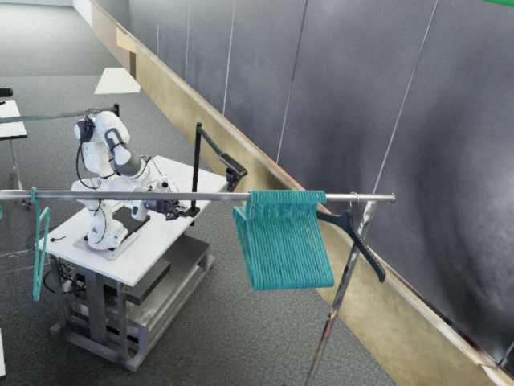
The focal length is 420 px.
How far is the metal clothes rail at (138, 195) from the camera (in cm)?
118.4
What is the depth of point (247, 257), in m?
1.38
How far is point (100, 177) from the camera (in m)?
2.04
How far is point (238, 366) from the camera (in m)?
2.62
